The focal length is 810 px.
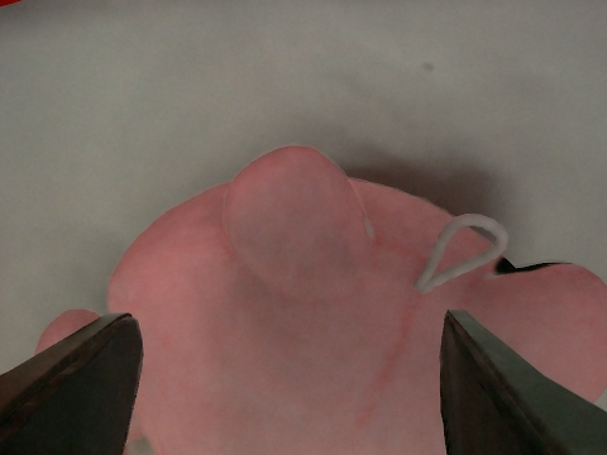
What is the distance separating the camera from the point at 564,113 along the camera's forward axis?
220mm

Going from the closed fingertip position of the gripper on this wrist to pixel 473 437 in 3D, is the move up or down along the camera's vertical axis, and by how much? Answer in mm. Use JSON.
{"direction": "down", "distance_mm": 17}

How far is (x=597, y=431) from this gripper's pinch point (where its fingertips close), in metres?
0.066

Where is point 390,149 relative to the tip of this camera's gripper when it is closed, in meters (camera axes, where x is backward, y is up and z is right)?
(-0.084, 0.035, 0.027)

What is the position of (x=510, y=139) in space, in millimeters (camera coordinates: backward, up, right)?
(-225, 25, 58)

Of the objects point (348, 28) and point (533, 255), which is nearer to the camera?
point (348, 28)

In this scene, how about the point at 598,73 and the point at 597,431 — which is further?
the point at 598,73

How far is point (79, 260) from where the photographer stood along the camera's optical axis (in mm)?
250

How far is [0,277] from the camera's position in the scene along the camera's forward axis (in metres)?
0.254

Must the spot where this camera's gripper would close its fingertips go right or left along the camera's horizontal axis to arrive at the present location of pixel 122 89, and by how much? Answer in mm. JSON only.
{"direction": "left", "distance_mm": 46}

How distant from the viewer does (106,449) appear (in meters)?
0.132

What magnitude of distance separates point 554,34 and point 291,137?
0.075 m

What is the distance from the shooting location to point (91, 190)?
0.238 meters

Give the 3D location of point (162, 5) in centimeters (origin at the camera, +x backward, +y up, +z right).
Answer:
(-21.2, 5.7, -3.6)

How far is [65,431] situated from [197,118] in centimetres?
12.9

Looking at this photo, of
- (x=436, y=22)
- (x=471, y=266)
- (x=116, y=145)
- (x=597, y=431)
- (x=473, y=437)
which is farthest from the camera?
(x=116, y=145)

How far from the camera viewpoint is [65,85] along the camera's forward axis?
0.732 feet

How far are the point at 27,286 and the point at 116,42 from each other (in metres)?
0.085

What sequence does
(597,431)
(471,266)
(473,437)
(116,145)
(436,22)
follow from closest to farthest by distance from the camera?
1. (597,431)
2. (473,437)
3. (471,266)
4. (436,22)
5. (116,145)

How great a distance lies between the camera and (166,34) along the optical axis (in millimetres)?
215

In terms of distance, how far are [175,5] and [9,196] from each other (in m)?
0.077

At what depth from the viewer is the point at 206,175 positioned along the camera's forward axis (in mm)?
234

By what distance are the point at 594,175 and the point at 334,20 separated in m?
0.086

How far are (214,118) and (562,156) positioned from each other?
3.86 inches

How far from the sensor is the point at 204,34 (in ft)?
0.705

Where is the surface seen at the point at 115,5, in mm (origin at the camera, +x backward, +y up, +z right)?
(-212, 57, -49)

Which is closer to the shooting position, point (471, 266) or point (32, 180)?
point (471, 266)
